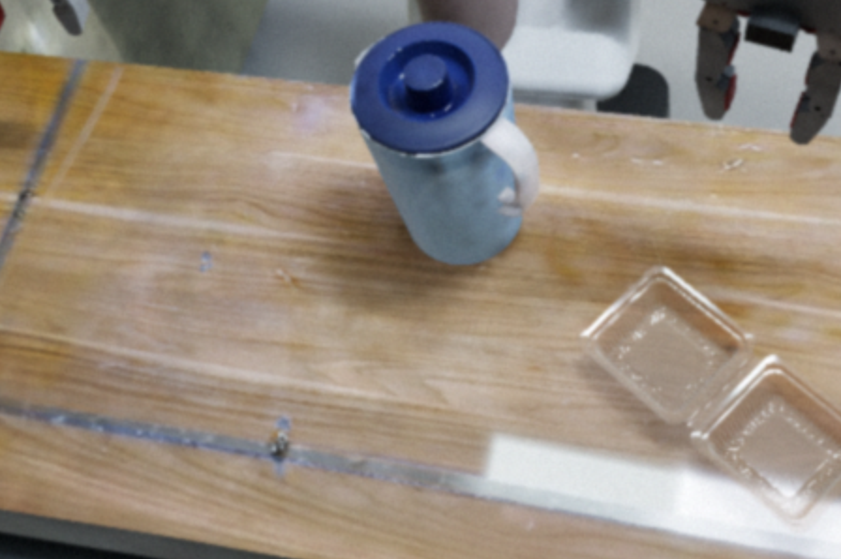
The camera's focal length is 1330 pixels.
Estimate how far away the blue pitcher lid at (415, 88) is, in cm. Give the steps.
Real span ≈ 15.8 cm
Edge pixels: (351, 88), (508, 88)
Span in pixels = 508 − 351 = 157 px
Depth = focal length × real span / span in pixels = 1330 × 15.8 / 157 = 133.8 cm
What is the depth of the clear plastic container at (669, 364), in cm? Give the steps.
Real span ≈ 28.3 cm
Edge pixels: (623, 292), (840, 495)
Span in pixels = √((840 − 623)² + (495 − 292)²) = 297 px
Depth = focal length × real span / span in pixels = 1330 × 28.3 / 297 = 126.7 cm
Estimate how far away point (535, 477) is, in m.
1.349
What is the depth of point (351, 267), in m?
1.530
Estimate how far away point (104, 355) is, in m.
1.534
